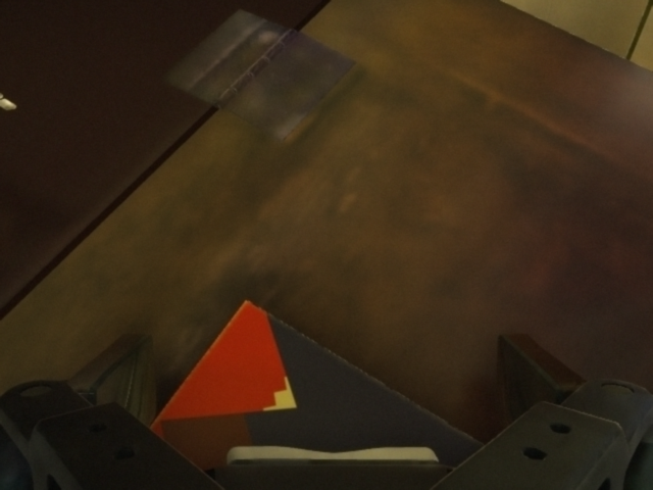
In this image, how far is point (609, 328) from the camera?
0.17 m

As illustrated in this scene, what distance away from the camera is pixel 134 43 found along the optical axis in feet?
0.73

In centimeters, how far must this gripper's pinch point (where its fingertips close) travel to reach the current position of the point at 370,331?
1.5

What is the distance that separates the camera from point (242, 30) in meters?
0.22

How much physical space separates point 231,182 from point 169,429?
0.09 m

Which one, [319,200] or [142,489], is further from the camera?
[319,200]

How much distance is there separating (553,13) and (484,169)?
657 mm

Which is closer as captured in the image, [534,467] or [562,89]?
[534,467]

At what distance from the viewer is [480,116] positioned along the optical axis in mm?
199

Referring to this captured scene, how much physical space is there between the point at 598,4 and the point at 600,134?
1.974ft

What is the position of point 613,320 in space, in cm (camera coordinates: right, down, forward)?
(8.2, 2.1, 16.6)

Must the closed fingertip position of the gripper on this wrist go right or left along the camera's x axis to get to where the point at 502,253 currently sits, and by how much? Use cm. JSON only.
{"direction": "right", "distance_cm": 5.3}

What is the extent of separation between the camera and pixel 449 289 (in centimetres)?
17.1

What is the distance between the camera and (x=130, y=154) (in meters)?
0.19

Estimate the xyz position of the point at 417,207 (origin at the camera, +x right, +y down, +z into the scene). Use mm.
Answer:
(29, -12, 183)

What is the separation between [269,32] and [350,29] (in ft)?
0.10

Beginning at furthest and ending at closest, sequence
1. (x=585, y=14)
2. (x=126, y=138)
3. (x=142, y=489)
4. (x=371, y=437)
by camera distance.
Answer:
(x=585, y=14) > (x=126, y=138) > (x=371, y=437) > (x=142, y=489)

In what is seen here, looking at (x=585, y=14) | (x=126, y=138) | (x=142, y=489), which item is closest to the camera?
(x=142, y=489)

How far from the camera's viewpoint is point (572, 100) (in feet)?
0.66

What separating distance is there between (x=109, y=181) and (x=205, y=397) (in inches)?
3.67

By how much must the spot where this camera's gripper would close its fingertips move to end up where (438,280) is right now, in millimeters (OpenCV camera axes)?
(33, -19, 14)

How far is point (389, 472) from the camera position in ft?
0.26

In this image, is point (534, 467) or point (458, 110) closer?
point (534, 467)

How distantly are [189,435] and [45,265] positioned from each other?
83 millimetres

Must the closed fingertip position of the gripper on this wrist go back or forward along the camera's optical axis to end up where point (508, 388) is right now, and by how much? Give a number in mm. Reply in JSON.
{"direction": "back", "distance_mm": 24}

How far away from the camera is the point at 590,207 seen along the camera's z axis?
18.3 cm

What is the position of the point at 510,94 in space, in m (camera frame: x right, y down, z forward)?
(0.064, -0.053, 0.203)
